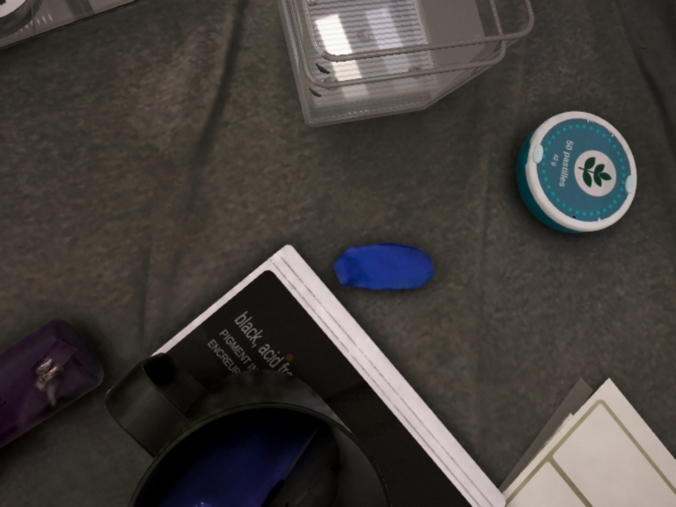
Need depth of the teal round tin @ 584,156 from the camera. -> About 29.6 cm
Is pixel 642,132 nearer to the point the photo was taken from than the purple umbrella @ 55,364? (yes/no) -> No
Estimate how far from the lens the clear bin @ 331,106 is. -> About 23.9 cm
If you measured from the camera, how much farther would pixel 610,470 be than pixel 55,281? -> About 4.1 cm
Pixel 412,481 closer than pixel 67,382? (yes/no) -> No
